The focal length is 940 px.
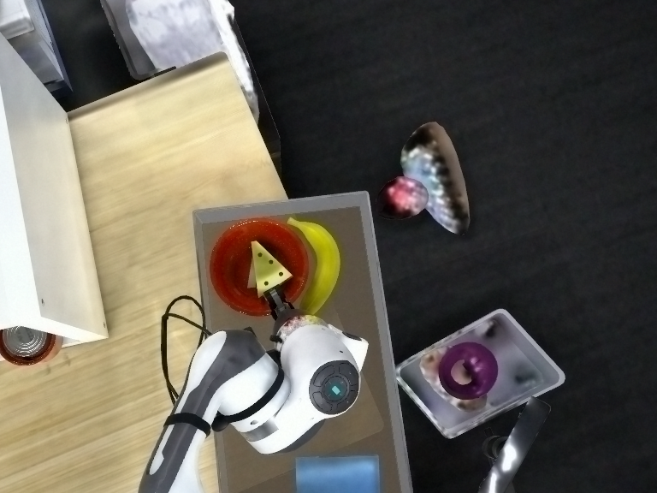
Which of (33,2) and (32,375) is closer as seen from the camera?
(32,375)

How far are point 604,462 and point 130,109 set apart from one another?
5.437 ft

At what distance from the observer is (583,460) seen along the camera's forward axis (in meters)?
2.546

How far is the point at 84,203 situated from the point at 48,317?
0.442 metres

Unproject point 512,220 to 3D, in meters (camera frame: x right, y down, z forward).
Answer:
(0.520, -0.074, 2.650)

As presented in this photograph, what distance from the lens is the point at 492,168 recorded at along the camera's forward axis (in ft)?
8.770

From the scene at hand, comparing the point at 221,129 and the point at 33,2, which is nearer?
the point at 221,129

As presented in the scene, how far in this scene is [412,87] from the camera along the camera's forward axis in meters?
2.705

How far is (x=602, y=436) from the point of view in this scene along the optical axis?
2.559m

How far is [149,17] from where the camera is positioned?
2.081 meters

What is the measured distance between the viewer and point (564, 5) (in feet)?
9.062

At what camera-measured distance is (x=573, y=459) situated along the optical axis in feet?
8.354

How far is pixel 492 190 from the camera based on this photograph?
2.662 metres

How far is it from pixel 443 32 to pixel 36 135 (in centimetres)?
167.0

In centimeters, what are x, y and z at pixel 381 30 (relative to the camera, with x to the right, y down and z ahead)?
(15.3, -62.8, 273.0)

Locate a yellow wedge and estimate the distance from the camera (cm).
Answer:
(268, 276), 153.0 cm

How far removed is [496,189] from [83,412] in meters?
1.505

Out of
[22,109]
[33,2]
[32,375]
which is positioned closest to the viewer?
[22,109]
